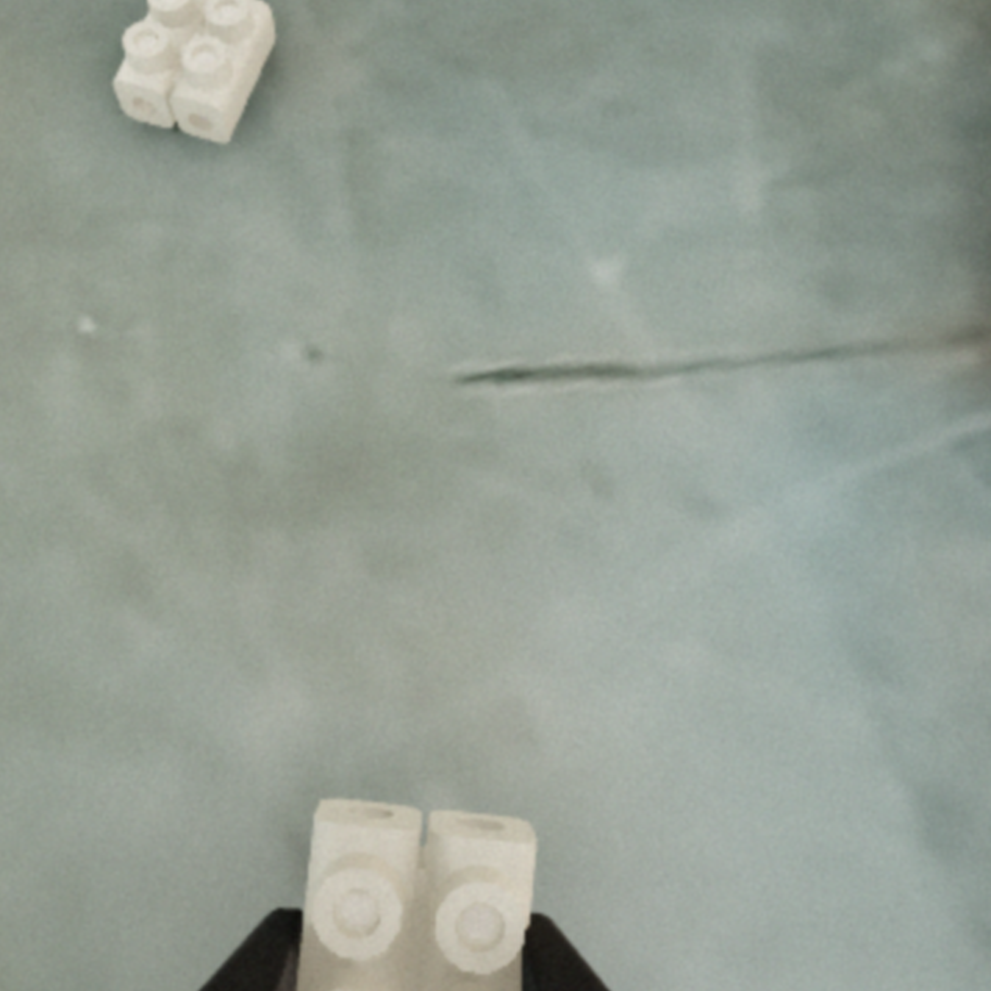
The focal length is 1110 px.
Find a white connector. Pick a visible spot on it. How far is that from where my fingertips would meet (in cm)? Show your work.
Where the fingertips would meet: pixel (409, 962), depth ≈ 11.0 cm
White connector: pixel (192, 56), depth ≈ 19.0 cm
Forward = object depth − fingertip depth = 19.0 − 11.0 = 8.0 cm
Right of the fingertips ≈ -3.6 cm
Down from the fingertips ≈ -12.1 cm
Total distance = √(forward² + right² + down²) = √(8.0² + (-3.6)² + (-12.1)²) = 14.9 cm
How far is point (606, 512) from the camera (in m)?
0.18
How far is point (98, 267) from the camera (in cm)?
19.3
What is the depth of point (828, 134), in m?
0.20
